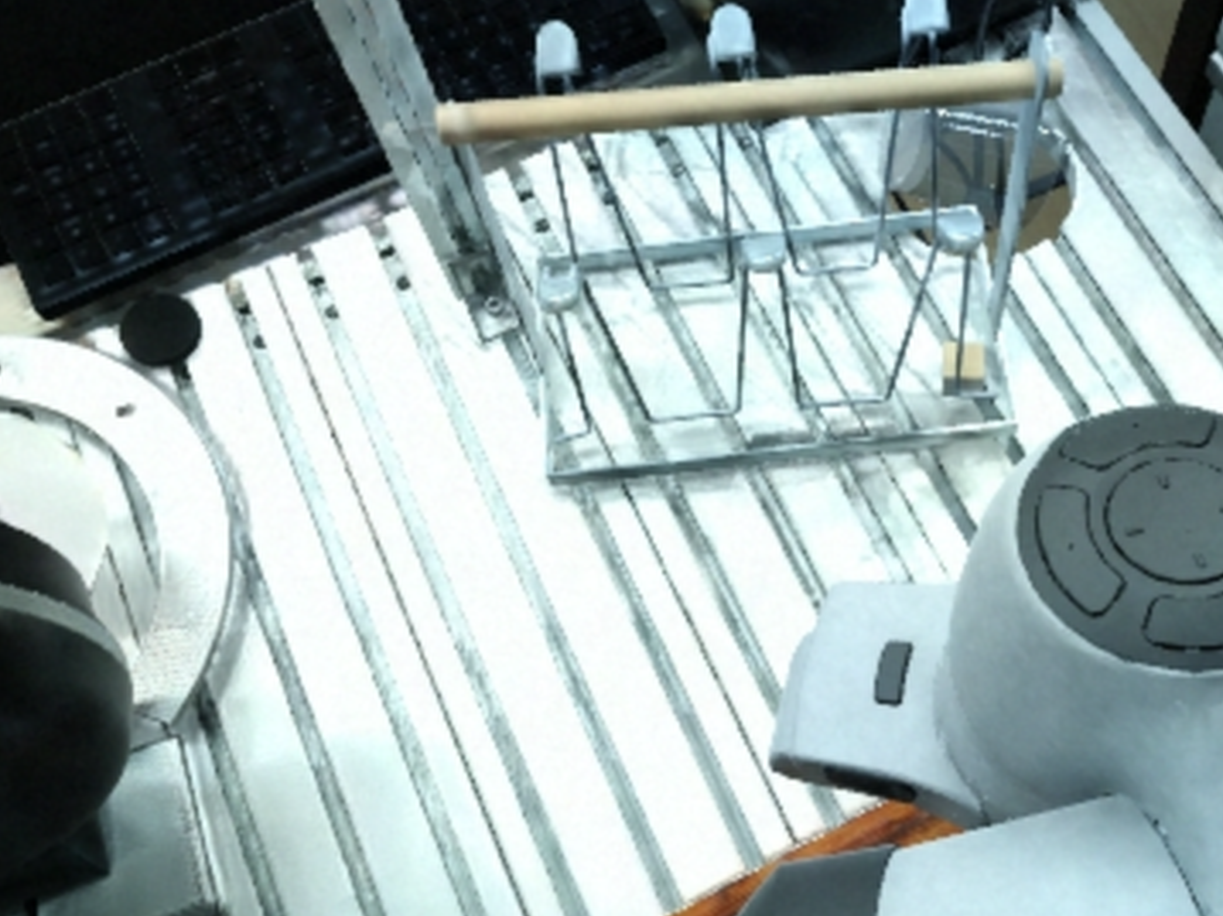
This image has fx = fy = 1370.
[request] I need the actual distance from the grey dish rack located at (x=476, y=121) to the black puck located at (x=155, y=343), not the on-screen one. Tell me briefly.
[reply] roughly 29.5 centimeters
[request] Judging by the image, how wide do you think the black puck is? Tell me briefly.
[reply] Probably around 4.2 centimeters.
